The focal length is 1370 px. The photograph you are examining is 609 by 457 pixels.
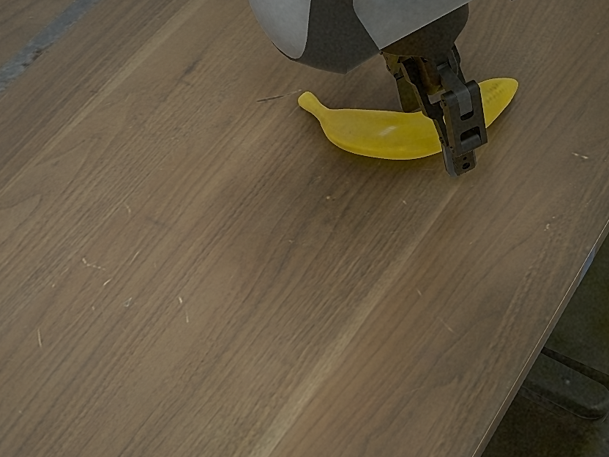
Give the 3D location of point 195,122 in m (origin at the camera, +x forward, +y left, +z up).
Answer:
(1.060, 0.084, 0.082)

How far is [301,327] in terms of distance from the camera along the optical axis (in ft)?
3.016

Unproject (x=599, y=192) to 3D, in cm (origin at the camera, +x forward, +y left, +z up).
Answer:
(102.1, -22.0, 2.7)

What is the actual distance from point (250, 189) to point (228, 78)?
0.420 ft

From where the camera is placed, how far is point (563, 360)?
2026 mm

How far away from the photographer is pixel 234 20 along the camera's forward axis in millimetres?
1153

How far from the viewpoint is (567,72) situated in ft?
3.671

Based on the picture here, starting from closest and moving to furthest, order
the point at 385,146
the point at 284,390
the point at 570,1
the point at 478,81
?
the point at 284,390 < the point at 385,146 < the point at 478,81 < the point at 570,1

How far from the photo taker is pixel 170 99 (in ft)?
3.539

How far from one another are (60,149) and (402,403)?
0.338m

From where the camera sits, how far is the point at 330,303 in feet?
3.069

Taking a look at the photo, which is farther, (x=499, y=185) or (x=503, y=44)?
(x=503, y=44)

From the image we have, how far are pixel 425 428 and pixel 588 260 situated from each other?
0.202m

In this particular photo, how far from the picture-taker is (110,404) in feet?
2.853

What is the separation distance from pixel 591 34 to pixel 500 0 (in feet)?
0.278

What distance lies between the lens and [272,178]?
1020 millimetres

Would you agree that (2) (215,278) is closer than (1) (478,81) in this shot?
Yes
